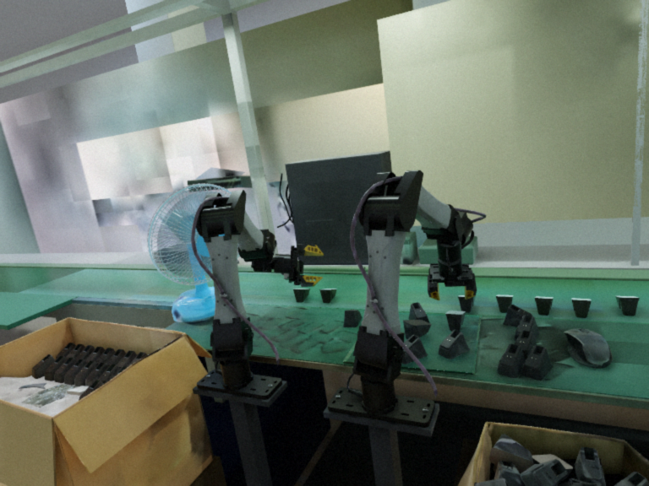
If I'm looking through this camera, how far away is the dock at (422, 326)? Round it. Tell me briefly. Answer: Maybe 41 inches.
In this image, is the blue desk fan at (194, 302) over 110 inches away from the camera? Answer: No
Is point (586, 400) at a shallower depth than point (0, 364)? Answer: Yes
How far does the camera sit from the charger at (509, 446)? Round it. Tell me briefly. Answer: Estimated at 29 inches.
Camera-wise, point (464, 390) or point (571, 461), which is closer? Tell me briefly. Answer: Looks like point (571, 461).
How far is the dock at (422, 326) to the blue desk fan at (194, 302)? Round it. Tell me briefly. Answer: Close to 30 inches.
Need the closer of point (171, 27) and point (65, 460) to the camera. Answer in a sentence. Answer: I'd say point (65, 460).
